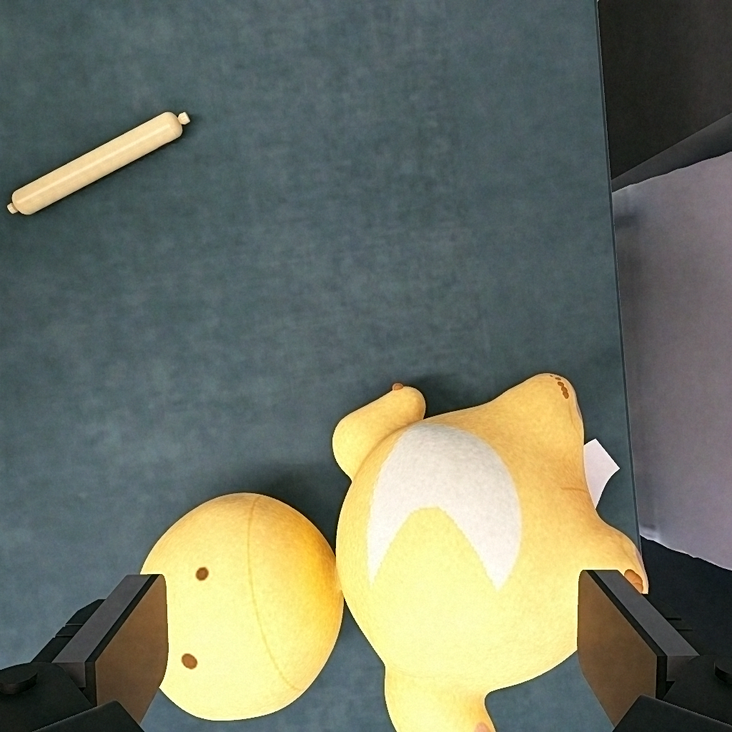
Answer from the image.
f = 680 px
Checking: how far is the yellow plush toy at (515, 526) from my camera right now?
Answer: Estimated at 23.7cm.
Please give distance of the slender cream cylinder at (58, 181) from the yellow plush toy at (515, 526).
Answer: I get 25.8cm.
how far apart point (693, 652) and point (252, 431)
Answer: They're about 26.2cm apart.
